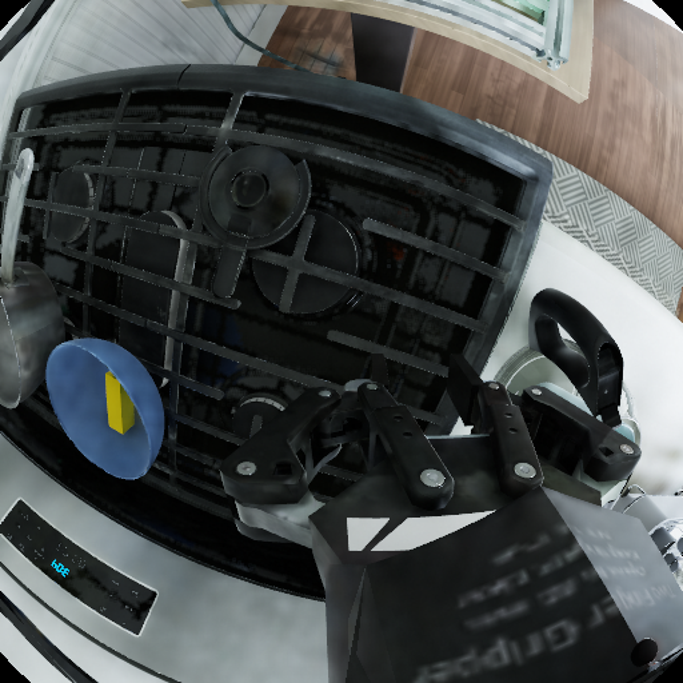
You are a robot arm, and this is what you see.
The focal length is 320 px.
what depth is the blue bowl at (94, 435) at
=> The camera is 31.0cm from the blue bowl at (94, 435).
what depth is the black lid at (274, 191) at
=> The camera is 23.9cm from the black lid at (274, 191).
what depth is the spot at pixel (140, 323) at
=> The camera is 29.6cm from the spot at pixel (140, 323).
what depth is the spot at pixel (263, 24) at
=> The camera is 77.8cm from the spot at pixel (263, 24).
what depth is the spot at pixel (122, 370) at
=> The camera is 24.7cm from the spot at pixel (122, 370).
what depth is the spot at pixel (351, 208) at
=> The camera is 30.5cm from the spot at pixel (351, 208).
How far does the camera sit from the spot at pixel (18, 347)?
=> It's 21.4cm away.
